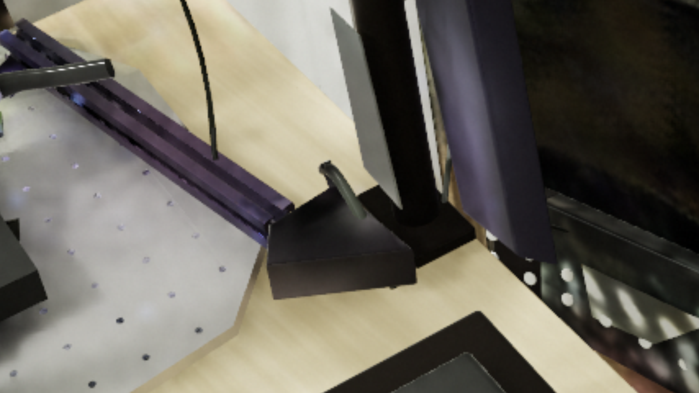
At what distance from the camera does the spot at pixel 380,354 appear (feet)? Tell me briefly.

4.2 ft.

Does the spot at pixel 590,233 fall at a range of less than 4.7 ft from the camera?

no

i need the depth for the spot at pixel 94,346
(Unit: feet) Answer in a sentence.

The depth is 4.3 ft.

I want to know how far the spot at pixel 41,388 is from the spot at pixel 380,354. (Unit: feet) Tell me briefly.

Roughly 0.7 ft in a straight line.

the depth at the spot at pixel 41,388 (feet)? Answer in a sentence.

It's roughly 4.3 ft from the lens.

Say how far the spot at pixel 485,30 is from the spot at pixel 94,346. (Unit: feet) Tell me briefly.

~1.1 ft

